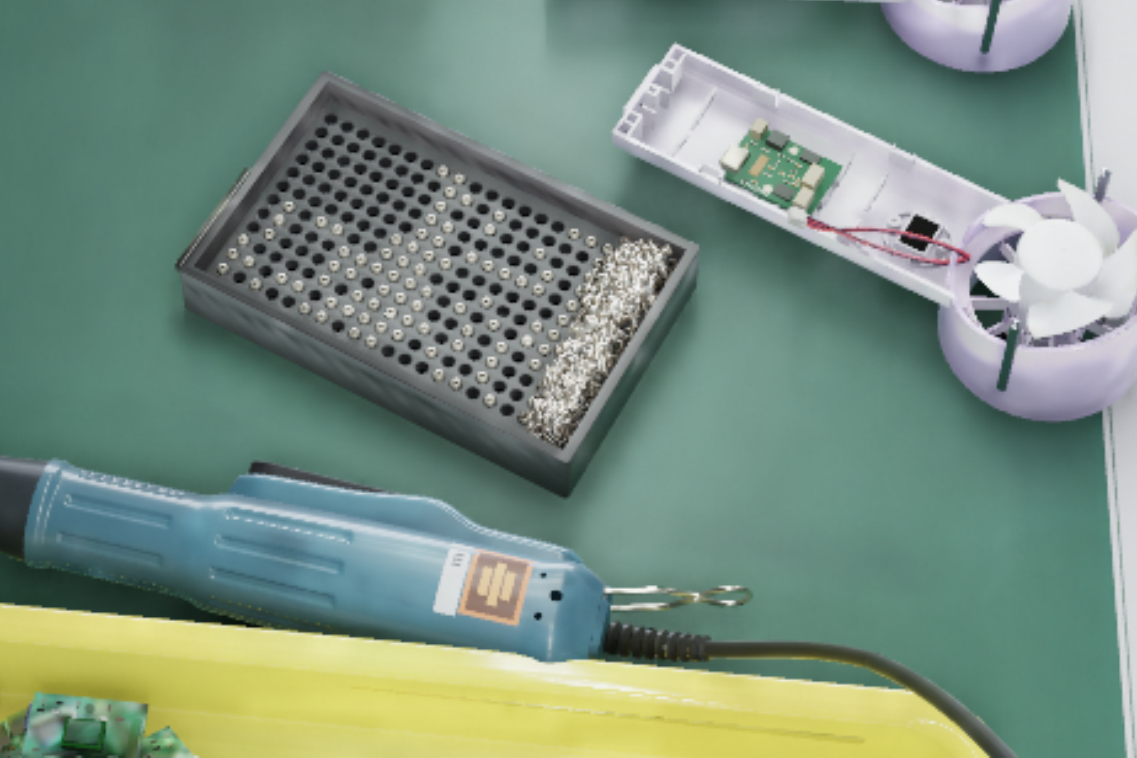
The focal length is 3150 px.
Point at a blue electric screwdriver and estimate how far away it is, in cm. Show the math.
Position in the image: (554, 606)
Endpoints: (238, 620), (273, 462)
Span in pixels = √((273 − 238)² + (620 − 462)²) = 162 px
Physical span ≈ 4.6 cm
Distance from the camera = focal length × physical span / span in pixels = 3150 × 4.6 / 162 = 89.4 cm
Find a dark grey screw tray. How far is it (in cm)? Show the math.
Position in the image: (441, 271)
Endpoints: (239, 175), (641, 376)
Span in pixels = √((641 − 239)² + (376 − 175)²) = 449 px
Physical span ≈ 14.1 cm
Distance from the camera = focal length × physical span / span in pixels = 3150 × 14.1 / 449 = 98.9 cm
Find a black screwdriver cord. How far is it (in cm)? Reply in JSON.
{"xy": [665, 641], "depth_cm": 88.0}
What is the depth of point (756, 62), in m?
1.038
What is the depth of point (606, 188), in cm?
100.7
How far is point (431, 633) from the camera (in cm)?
87.9
